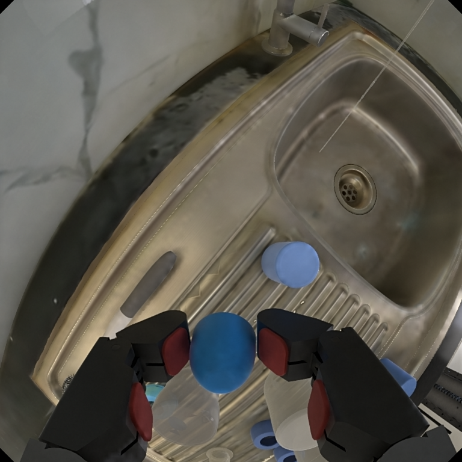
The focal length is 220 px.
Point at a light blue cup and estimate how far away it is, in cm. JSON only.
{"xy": [294, 269], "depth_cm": 16.2}
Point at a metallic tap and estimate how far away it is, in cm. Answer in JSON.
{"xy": [277, 42], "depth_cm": 22.0}
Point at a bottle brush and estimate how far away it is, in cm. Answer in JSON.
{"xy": [169, 260], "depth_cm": 21.0}
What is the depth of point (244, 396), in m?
0.210
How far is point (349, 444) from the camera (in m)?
0.050
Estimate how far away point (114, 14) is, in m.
0.092
